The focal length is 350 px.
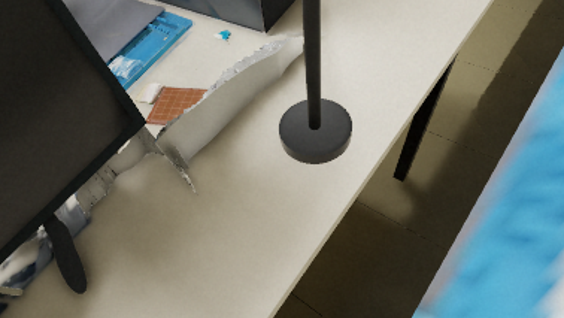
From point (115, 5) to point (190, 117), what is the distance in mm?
421

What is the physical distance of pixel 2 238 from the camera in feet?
1.087

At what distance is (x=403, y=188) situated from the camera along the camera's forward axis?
128.1 cm

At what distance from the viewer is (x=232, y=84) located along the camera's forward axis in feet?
1.467

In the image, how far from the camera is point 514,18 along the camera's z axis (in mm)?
1682

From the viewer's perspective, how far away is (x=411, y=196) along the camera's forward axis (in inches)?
49.72

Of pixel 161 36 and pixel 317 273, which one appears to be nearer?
pixel 161 36

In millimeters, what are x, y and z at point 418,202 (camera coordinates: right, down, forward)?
(461, 155, 1248)

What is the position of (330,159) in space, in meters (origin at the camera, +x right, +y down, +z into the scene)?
(0.056, 0.002, 0.428)

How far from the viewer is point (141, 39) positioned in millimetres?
603

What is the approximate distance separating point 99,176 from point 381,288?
3.101 ft

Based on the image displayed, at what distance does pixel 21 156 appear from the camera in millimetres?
315

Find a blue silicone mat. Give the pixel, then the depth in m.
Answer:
(149,45), 0.594 m

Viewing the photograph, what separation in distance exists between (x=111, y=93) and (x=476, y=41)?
1.676 m

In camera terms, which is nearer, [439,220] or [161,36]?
[161,36]

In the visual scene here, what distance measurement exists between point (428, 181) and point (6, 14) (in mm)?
1276

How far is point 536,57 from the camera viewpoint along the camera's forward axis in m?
1.547

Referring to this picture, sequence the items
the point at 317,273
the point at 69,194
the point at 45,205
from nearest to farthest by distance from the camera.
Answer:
the point at 45,205 < the point at 69,194 < the point at 317,273
